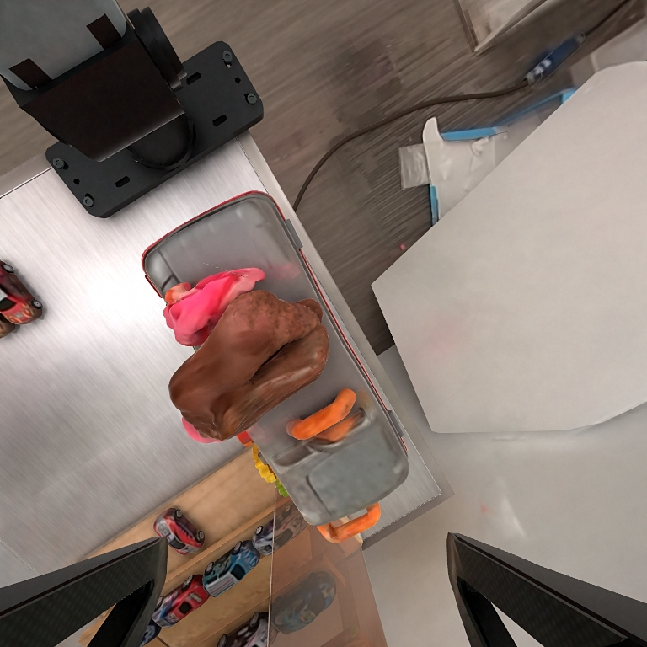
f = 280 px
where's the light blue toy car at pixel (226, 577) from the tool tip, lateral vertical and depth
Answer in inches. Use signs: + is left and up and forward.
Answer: (+3.9, -6.8, +8.8)
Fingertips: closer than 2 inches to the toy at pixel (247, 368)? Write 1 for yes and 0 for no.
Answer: 0
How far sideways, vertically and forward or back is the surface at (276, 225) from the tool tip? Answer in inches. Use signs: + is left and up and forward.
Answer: (+1.1, +6.0, +3.6)
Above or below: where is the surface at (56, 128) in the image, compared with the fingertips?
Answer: above
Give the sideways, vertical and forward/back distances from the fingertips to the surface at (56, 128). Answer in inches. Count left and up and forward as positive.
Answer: (+5.5, +7.3, +1.9)
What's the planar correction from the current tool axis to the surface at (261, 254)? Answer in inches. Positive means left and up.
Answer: (+1.5, +5.1)
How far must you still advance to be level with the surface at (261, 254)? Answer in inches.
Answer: 3.5
